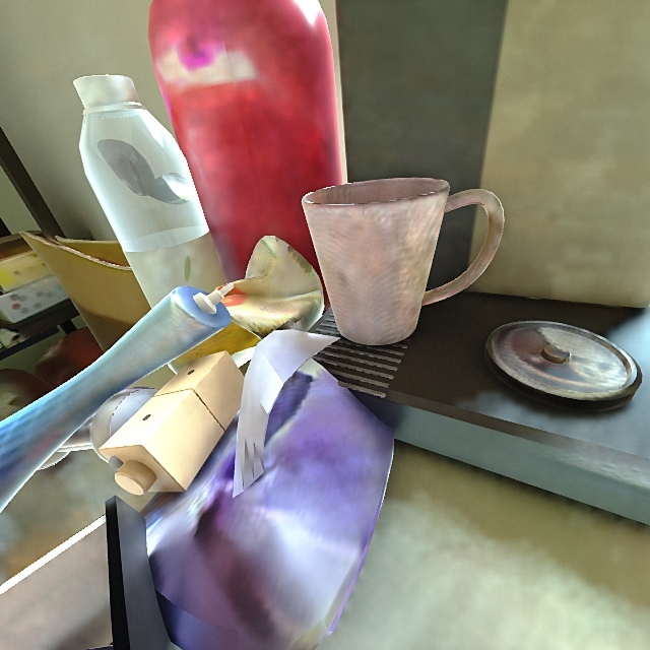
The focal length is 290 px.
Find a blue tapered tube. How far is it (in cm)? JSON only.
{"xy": [66, 412], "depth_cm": 17.1}
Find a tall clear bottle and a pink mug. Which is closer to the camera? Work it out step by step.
Tall clear bottle: at (133, 152), depth ≈ 23.8 cm
Pink mug: at (373, 258), depth ≈ 18.5 cm
Comparison: 18.5 < 23.8
Closer: pink mug
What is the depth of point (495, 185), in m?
0.239
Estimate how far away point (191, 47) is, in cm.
24.0
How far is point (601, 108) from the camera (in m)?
0.192
